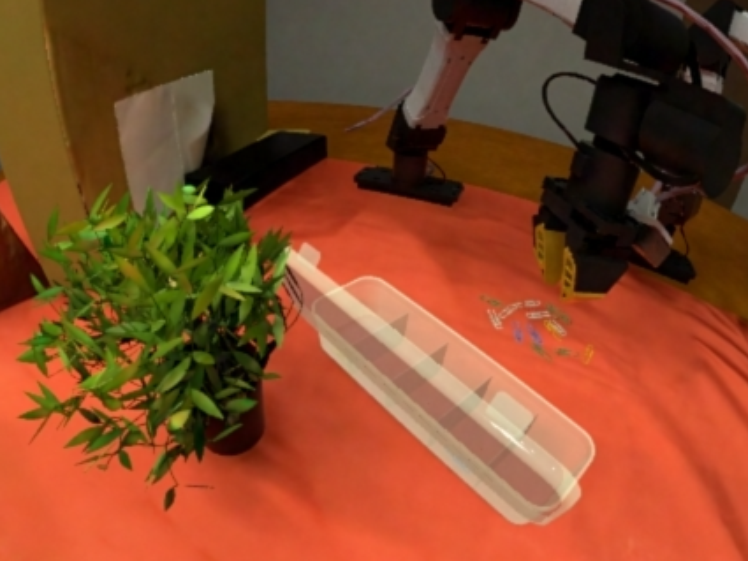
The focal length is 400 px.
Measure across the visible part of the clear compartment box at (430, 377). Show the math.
Real size ≈ 9.5 cm
Endpoints: (397, 420), (463, 337)
Size in the image = sqrt((463 - 397)^2 + (420 - 337)^2) = 106 px
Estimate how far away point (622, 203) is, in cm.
26.3
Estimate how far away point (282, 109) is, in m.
1.23
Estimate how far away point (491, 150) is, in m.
0.95
